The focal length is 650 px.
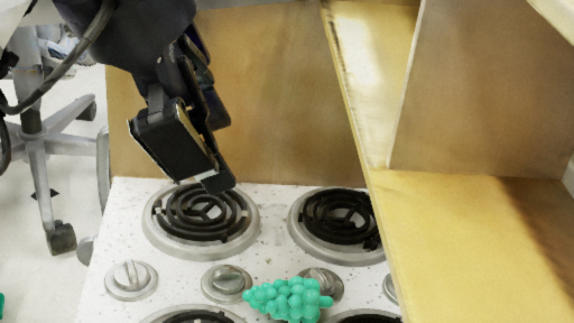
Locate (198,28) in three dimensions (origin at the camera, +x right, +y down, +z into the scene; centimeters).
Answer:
(-9.4, -14.2, 69.6)

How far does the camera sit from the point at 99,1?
13.93 inches

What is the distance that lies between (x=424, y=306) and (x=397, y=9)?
0.427 metres

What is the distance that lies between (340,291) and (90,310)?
24.7 cm

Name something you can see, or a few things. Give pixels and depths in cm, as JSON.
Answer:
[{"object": "green grape toy", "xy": [284, 300], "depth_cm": 61.1}, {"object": "hob knob", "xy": [136, 278], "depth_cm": 63.7}]

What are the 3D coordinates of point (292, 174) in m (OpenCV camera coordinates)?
(0.006, 0.016, 0.810)

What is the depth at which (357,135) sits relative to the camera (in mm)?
462

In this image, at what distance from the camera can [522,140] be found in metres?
0.420

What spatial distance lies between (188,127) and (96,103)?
69.13 inches

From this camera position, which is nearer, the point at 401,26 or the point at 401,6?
the point at 401,26

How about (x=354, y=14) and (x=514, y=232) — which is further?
(x=354, y=14)

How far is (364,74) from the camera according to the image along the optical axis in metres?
0.544

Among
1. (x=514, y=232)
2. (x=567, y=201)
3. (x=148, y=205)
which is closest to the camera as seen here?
(x=514, y=232)

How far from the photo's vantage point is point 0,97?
392 mm

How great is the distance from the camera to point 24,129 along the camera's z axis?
1603 mm

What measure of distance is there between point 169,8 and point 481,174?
0.228m

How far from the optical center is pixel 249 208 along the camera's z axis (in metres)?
0.757

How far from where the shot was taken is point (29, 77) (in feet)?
4.016
